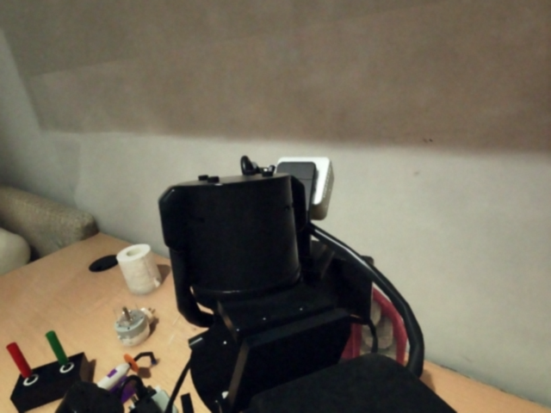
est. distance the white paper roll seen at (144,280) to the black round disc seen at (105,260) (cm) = 25
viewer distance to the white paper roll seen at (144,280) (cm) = 74
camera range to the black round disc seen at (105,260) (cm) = 90
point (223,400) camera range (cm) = 11
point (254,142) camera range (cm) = 55
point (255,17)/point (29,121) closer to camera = point (255,17)
